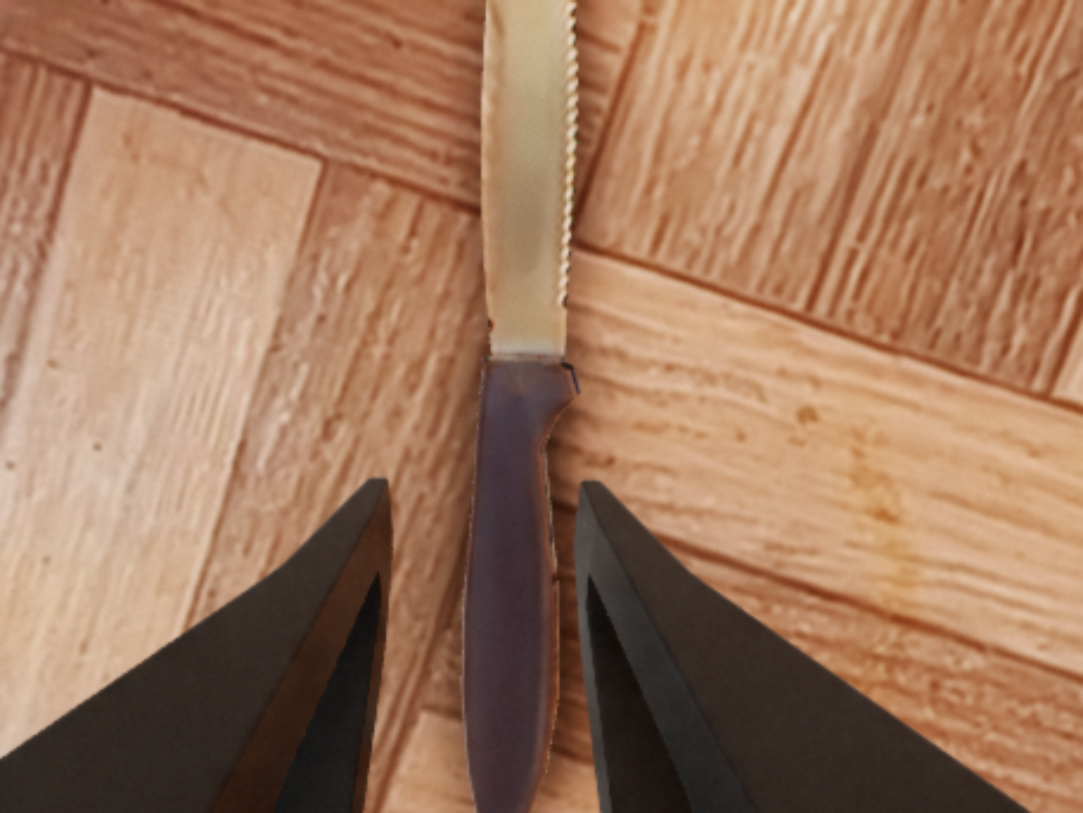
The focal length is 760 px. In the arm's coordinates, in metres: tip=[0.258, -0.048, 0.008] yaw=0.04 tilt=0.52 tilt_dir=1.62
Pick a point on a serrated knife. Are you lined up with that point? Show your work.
Serrated knife: at (513, 119)
Where the gripper would land: (484, 481)
Gap right in the picture ≈ 0.005 m
Gap up in the picture ≈ 0.069 m
Picture right, in the arm's axes = (cos(yaw), sin(yaw)) = (cos(0.04), sin(0.04)) = (0.999, 0.040)
Picture up, in the arm's axes = (-sin(yaw), cos(yaw)) = (-0.040, 0.999)
Move = gap right · picture right + gap up · picture up = 0.005 · (0.999, 0.040) + 0.069 · (-0.040, 0.999) = (0.002, 0.069) m
New position = tip + move = (0.258, -0.048) + (0.002, 0.069) = (0.260, 0.021) m
Distance to move = √(0.002² + 0.069²) = 0.069 m
Lined up (within 0.02 m)? 0.069 ≥ 0.02, so no
